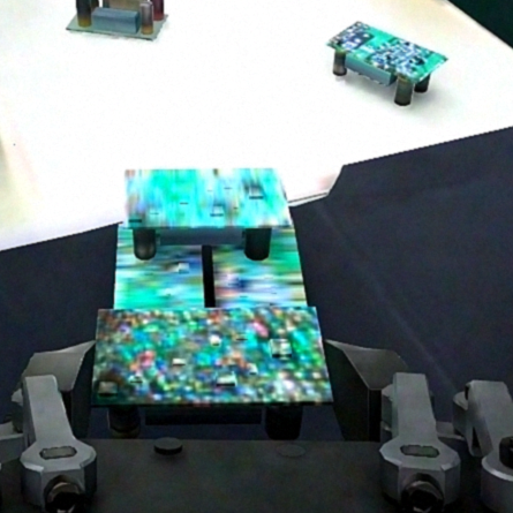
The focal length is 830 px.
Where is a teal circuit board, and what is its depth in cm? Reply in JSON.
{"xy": [234, 363], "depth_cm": 21.7}
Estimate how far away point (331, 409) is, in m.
0.29
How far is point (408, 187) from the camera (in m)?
0.39
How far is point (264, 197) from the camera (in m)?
0.31
